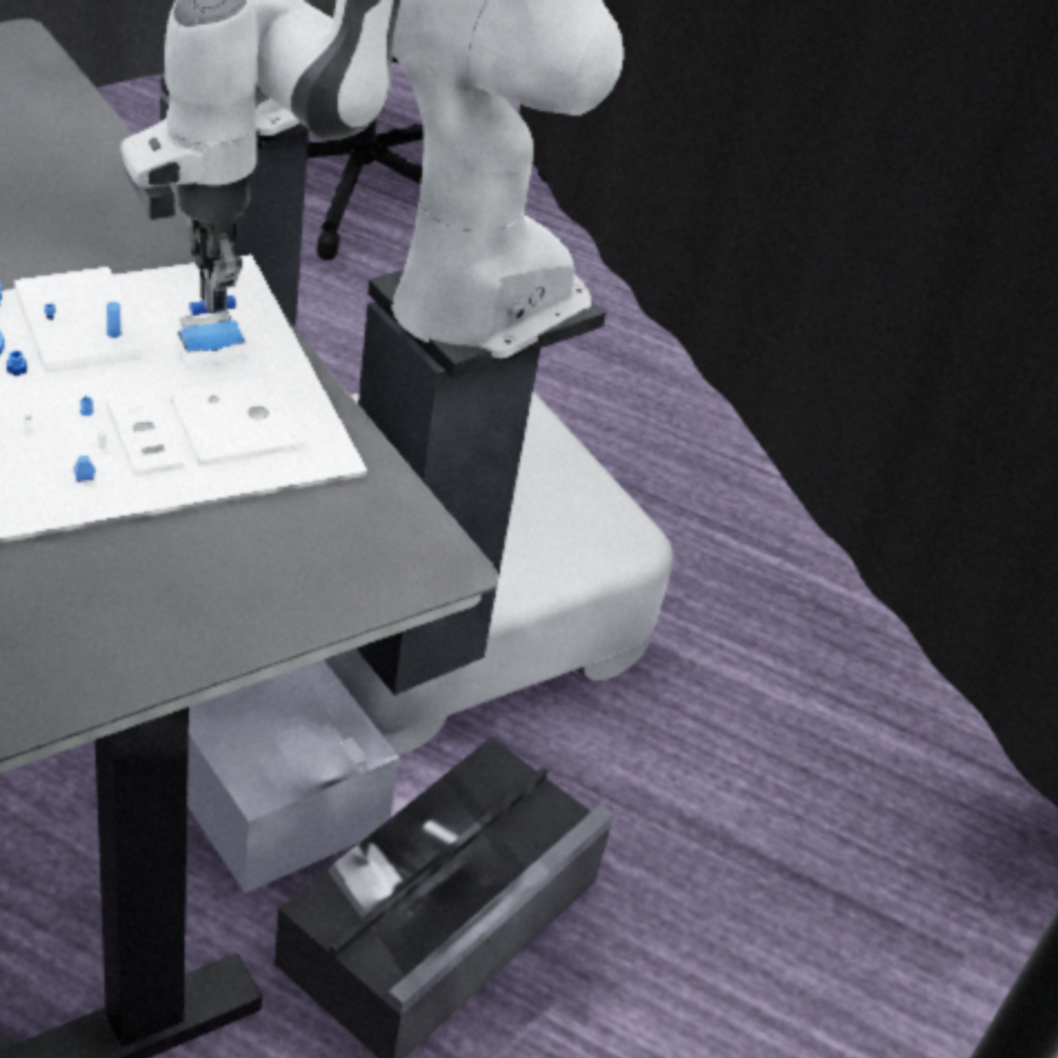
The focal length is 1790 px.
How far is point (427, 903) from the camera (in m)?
2.162
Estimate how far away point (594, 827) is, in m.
2.228
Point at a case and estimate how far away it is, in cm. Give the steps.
Position in the image: (472, 843)
Edges: (319, 1004), (557, 784)
Span in the image = √((557 − 319)² + (1004 − 784)²) = 324 px
Physical span ≈ 41.6 cm
Depth = focal length × physical span / span in the image = 1790 × 41.6 / 324 = 229.8 cm
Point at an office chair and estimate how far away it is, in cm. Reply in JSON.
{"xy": [358, 145], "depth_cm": 343.7}
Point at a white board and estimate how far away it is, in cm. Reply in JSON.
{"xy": [254, 405], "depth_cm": 182.4}
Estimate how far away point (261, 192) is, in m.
2.297
